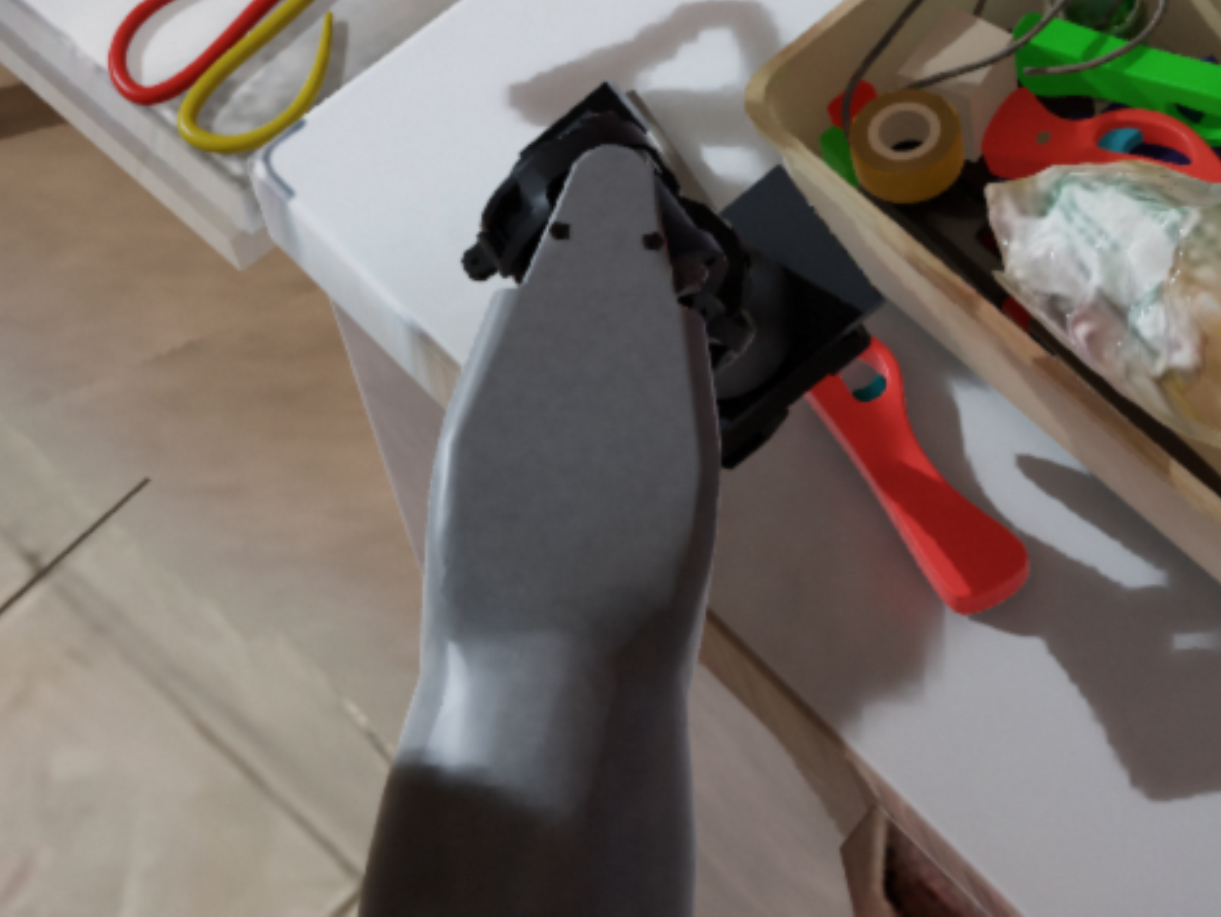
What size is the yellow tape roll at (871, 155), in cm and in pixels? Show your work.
Physical span ≈ 4.5 cm
Edge pixels: (908, 90), (908, 203)
Span in the image = 203 - 90 = 113 px
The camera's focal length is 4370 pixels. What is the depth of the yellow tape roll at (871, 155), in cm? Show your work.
Depth = focal length × physical span / span in the image = 4370 × 4.5 / 113 = 174.0 cm
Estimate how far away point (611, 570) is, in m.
1.357
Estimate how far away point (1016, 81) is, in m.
1.726
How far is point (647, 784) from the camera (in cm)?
133.4
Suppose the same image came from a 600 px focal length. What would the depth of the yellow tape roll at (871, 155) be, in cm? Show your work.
Depth = focal length × physical span / span in the image = 600 × 4.5 / 113 = 23.9 cm
